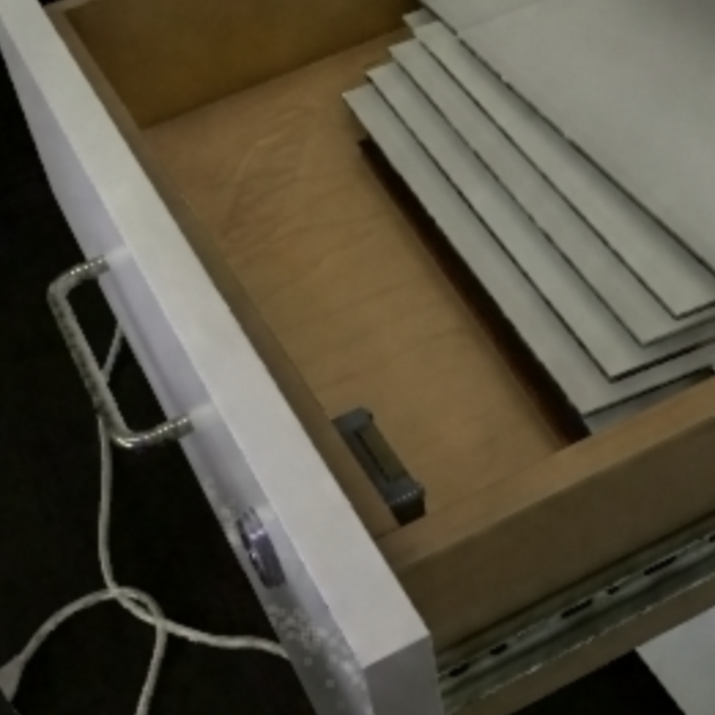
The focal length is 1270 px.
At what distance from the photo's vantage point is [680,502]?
1.317 feet

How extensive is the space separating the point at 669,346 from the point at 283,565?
0.600 ft

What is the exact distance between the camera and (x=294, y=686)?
4.013 feet

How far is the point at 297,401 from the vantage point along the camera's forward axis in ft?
1.313

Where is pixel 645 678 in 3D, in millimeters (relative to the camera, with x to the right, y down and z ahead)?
(248, 275, 1195)

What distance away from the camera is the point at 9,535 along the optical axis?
1.372 metres

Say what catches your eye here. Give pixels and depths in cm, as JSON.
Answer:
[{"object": "open drawer", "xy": [352, 360], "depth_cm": 52.2}]

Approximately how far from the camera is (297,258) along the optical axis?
1.857ft

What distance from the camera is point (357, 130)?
62.4 centimetres

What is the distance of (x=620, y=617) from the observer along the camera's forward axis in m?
0.417

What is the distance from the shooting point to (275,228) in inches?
22.90

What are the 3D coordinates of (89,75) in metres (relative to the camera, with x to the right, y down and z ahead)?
(-0.118, -0.124, 0.541)
